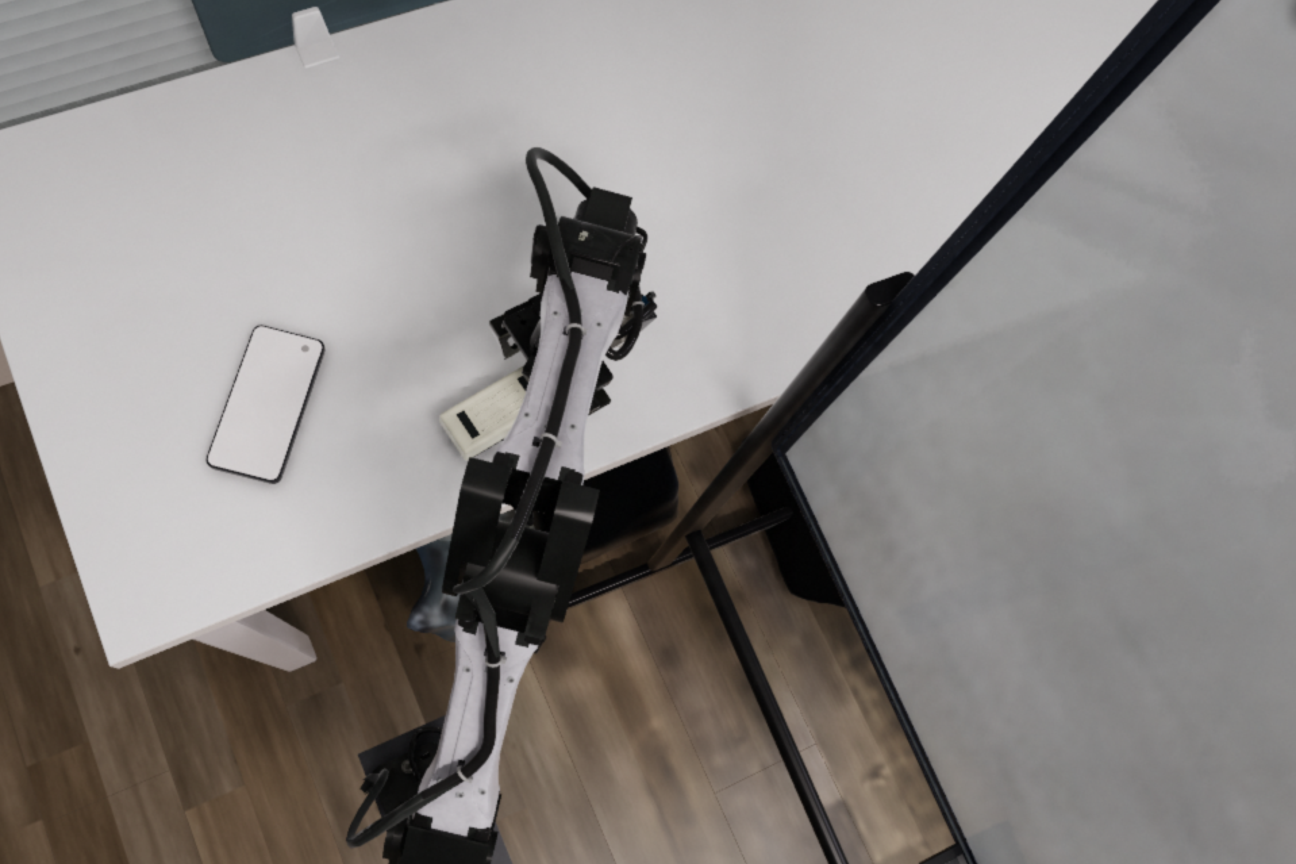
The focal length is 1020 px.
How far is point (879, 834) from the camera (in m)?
1.757
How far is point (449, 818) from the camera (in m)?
0.805
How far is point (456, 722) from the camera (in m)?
0.773
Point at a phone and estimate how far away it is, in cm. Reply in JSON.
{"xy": [256, 388], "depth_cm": 104.8}
